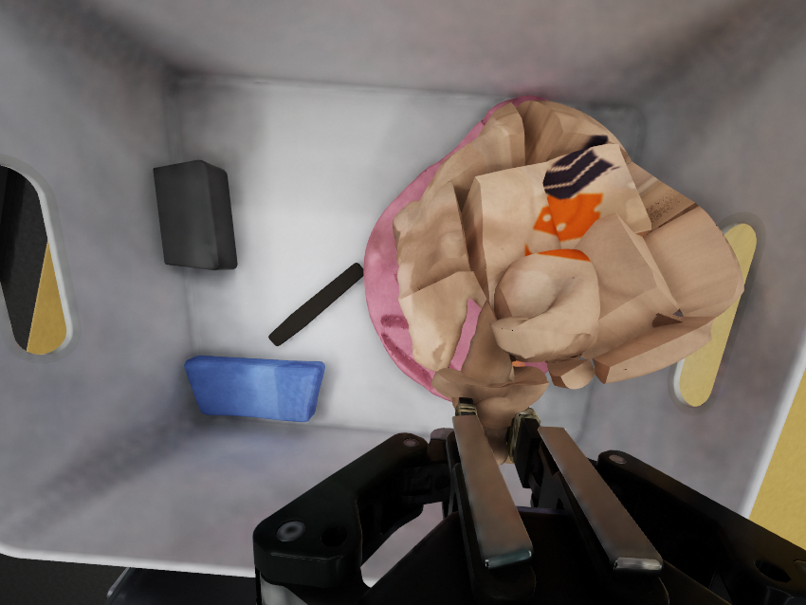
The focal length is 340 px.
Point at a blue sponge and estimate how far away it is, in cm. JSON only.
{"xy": [265, 385], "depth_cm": 28.9}
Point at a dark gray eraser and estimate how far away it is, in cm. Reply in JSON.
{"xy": [192, 208], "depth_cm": 25.0}
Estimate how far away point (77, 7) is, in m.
0.185
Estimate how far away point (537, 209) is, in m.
0.181
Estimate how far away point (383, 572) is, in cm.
17.9
